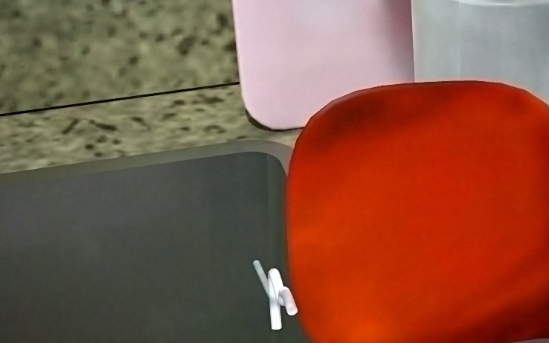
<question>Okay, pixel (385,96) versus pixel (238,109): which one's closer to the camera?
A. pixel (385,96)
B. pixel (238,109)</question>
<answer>A</answer>
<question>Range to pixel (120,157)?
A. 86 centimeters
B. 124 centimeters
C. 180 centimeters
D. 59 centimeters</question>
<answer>C</answer>
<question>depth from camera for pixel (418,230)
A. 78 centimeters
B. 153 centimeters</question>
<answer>B</answer>
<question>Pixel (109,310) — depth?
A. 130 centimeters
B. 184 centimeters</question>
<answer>B</answer>
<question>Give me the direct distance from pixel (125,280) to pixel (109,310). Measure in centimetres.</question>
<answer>3 centimeters</answer>
